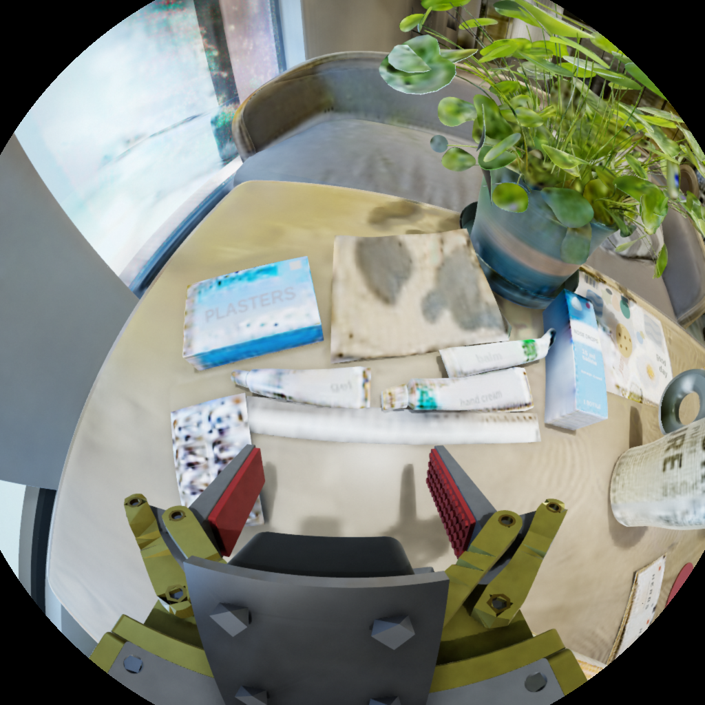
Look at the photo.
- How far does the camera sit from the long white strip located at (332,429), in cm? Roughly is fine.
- About 19 centimeters
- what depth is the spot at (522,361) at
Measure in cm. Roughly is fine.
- About 20 centimeters
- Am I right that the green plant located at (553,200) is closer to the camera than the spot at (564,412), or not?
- Yep
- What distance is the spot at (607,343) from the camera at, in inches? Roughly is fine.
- About 9 inches
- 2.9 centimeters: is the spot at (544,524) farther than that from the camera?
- Yep
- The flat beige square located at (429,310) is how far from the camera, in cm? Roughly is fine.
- About 22 centimeters
